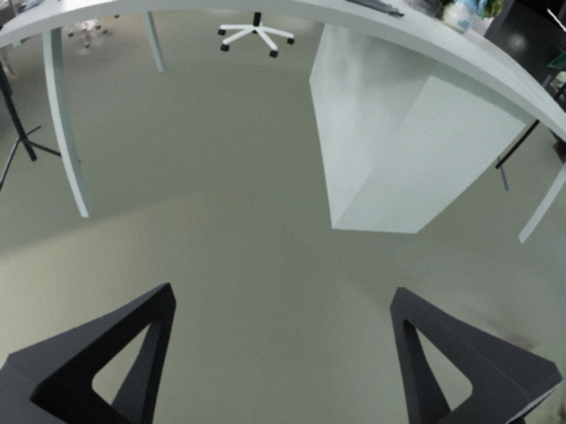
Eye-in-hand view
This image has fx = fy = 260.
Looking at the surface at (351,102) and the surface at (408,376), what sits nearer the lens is the surface at (408,376).
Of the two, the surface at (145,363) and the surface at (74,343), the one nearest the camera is the surface at (74,343).
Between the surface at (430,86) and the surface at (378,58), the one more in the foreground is the surface at (430,86).
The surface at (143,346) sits 8.5 cm from the camera.
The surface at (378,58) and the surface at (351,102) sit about 21.7 cm from each other.
